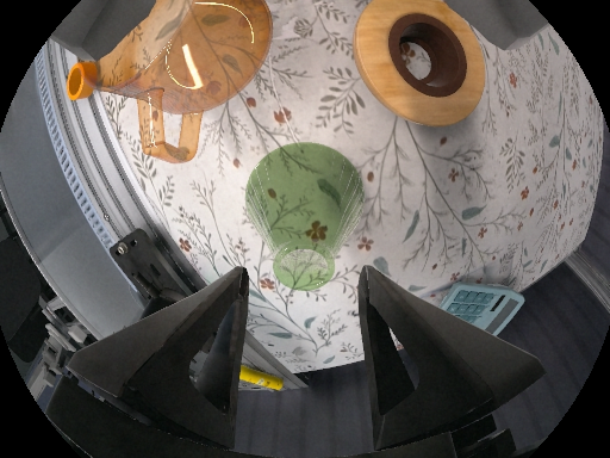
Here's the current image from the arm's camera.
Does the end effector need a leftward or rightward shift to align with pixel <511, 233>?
The answer is right.
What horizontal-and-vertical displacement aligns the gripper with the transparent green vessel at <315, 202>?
0.6 centimeters to the right and 2.3 centimeters up to line up with the transparent green vessel at <315, 202>.
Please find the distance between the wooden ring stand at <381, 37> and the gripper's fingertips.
14.4 centimeters away.
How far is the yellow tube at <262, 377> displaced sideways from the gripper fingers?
Maybe 7.3 centimeters to the left.
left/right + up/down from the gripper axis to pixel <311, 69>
Aligning the claw with pixel <311, 69> in the end effector's frame takes 0.5 centimeters to the right and 10.3 centimeters up.
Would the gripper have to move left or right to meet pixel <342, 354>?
Pretty sure it's right.
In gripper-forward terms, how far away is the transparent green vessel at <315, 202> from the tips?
About 3.6 centimeters.
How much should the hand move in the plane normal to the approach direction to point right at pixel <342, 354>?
In the gripper frame, pointing the fingers straight at pixel <342, 354> calls for a shift of 5.7 centimeters to the right and 23.8 centimeters down.
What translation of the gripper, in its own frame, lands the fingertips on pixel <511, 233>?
In gripper coordinates, the offset from the fingertips to pixel <511, 233> is 25.7 centimeters to the right, 2.8 centimeters down and 9.0 centimeters forward.
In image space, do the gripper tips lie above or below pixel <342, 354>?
The gripper tips appear above pixel <342, 354> in the image.
